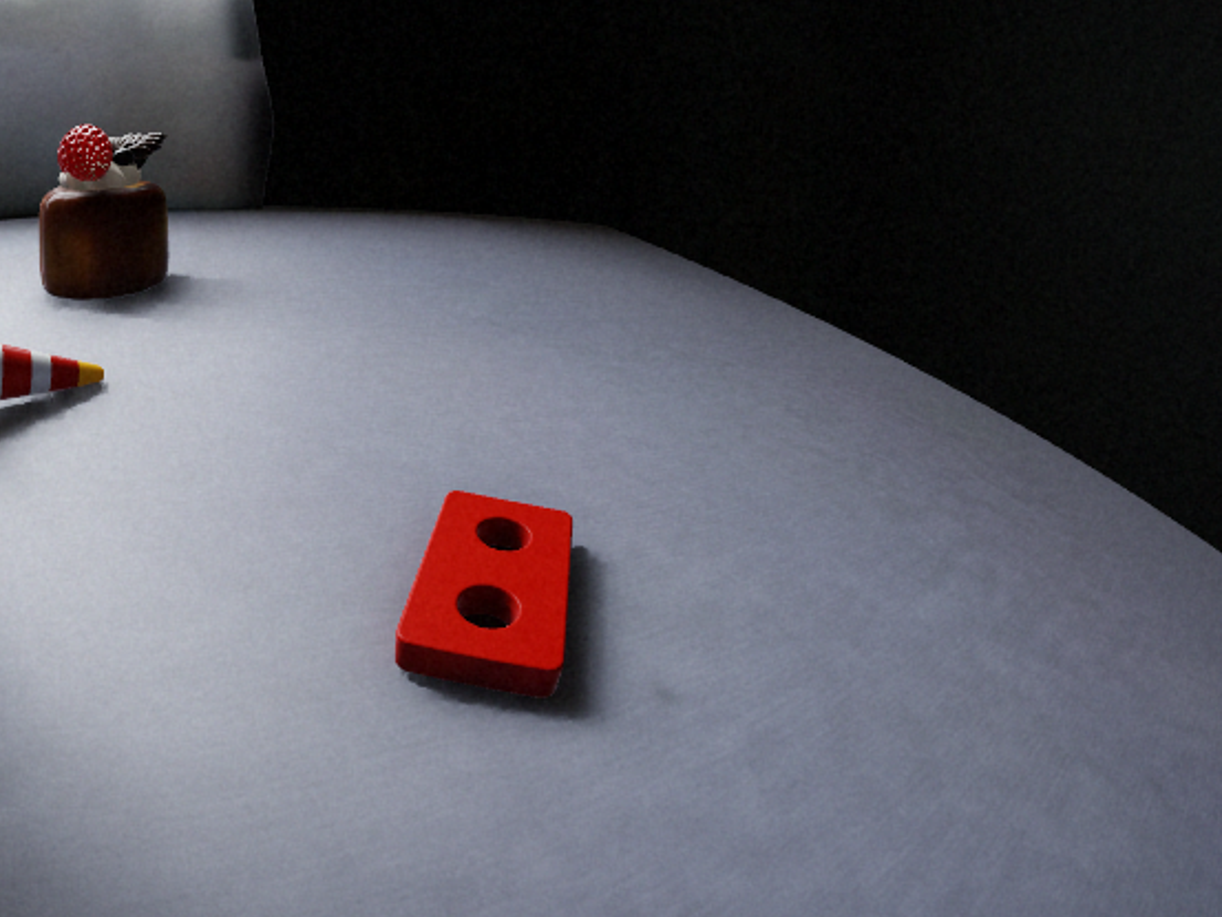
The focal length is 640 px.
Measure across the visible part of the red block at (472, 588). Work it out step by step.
Physical size ≈ 2.5 cm
Endpoints: (415, 577), (567, 608)
Size in the image = √((567 - 415)² + (608 - 577)²) = 155 px
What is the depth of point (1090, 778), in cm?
7.4
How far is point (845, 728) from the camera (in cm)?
9.0
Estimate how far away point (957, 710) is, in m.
0.09
